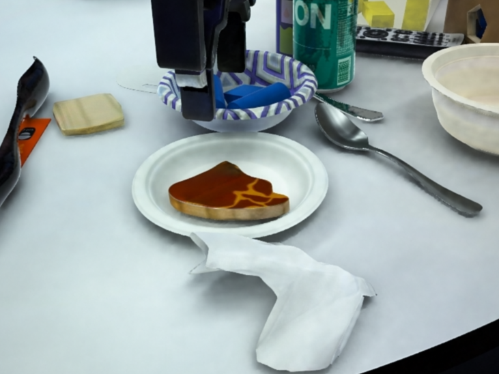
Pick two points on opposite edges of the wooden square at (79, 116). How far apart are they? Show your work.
True size ≈ 6.4 cm
Edges: (56, 121), (121, 108)
Size in pixels = √((121 - 56)² + (121 - 108)²) = 66 px
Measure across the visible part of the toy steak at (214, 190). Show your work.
True size ≈ 8.1 cm
Edges: (167, 190), (272, 190)
Size in pixels = 272 - 167 = 105 px
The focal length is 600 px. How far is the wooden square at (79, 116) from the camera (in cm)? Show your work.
Depth = focal length · true size / size in pixels = 600 · 6.4 / 66 = 58.2 cm
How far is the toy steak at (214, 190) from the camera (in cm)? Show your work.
Depth = focal length · true size / size in pixels = 600 · 8.1 / 105 = 46.3 cm
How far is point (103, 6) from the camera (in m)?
0.899
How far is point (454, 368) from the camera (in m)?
1.229
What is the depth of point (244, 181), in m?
0.465
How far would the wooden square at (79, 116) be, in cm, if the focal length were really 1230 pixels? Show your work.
Depth = focal length · true size / size in pixels = 1230 · 6.4 / 66 = 119.3 cm
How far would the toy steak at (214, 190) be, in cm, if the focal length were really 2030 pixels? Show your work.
Depth = focal length · true size / size in pixels = 2030 · 8.1 / 105 = 156.6 cm
